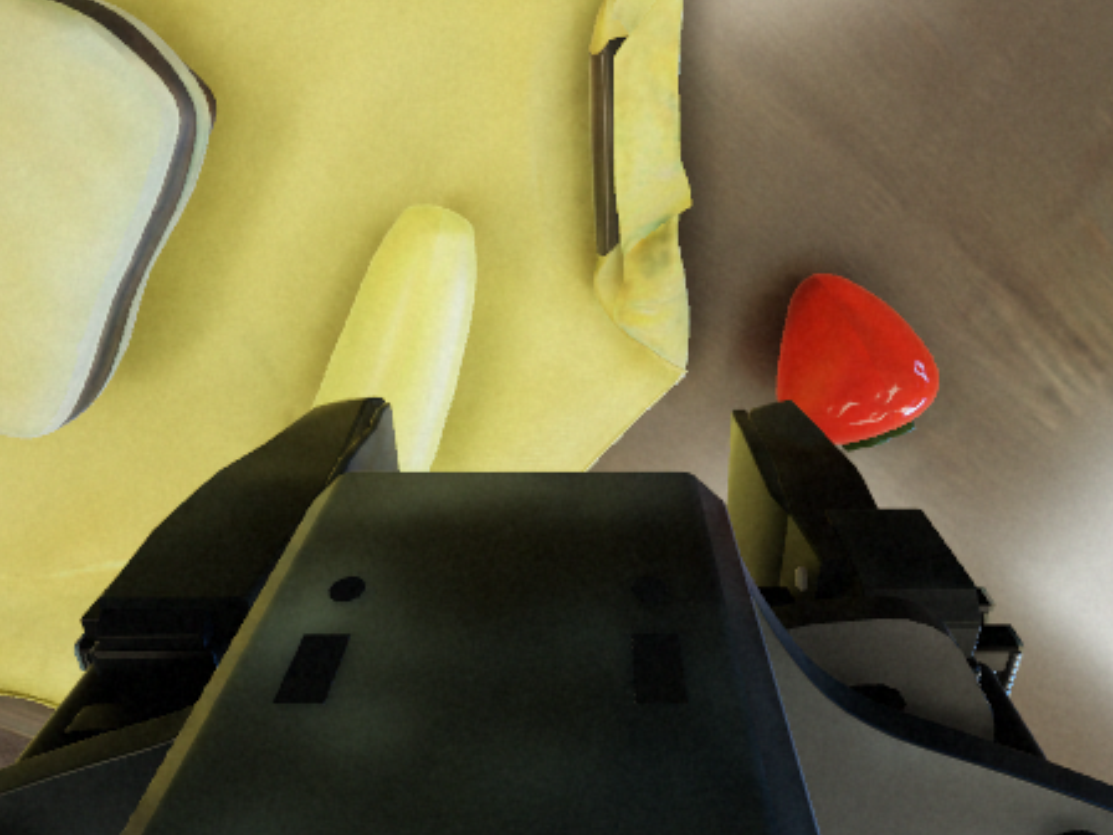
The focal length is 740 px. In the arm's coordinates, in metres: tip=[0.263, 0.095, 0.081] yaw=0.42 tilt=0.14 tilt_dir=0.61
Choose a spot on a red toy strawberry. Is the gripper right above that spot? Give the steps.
Red toy strawberry: at (853, 388)
Where the gripper would land: (527, 296)
Gap right in the image: about 0.076 m
Gap up in the image: about -0.015 m
Image right, in the arm's axes = (cos(yaw), sin(yaw)) = (cos(0.42), sin(0.42)) = (0.913, 0.408)
Image up, in the arm's axes = (-sin(yaw), cos(yaw)) = (-0.408, 0.913)
Move = gap right * image right + gap up * image up = 0.076 * (0.913, 0.408) + (-0.015) * (-0.408, 0.913) = (0.076, 0.017) m
Target = tip + move = (0.263, 0.095) + (0.076, 0.017) = (0.339, 0.112) m
Length of the move = sqrt(0.076^2 + 0.017^2) = 0.078 m
Lined up (within 0.02 m)? 0.078 >= 0.02, so no
